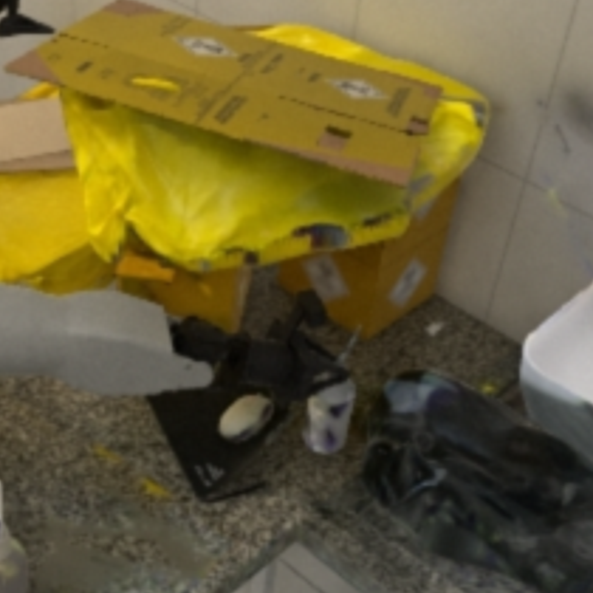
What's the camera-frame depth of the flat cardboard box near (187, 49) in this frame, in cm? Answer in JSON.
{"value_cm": 149}

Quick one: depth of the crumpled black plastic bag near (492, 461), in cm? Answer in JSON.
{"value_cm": 147}

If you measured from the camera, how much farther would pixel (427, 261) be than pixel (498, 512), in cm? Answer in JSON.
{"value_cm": 35}

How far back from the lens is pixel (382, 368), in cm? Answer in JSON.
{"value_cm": 167}

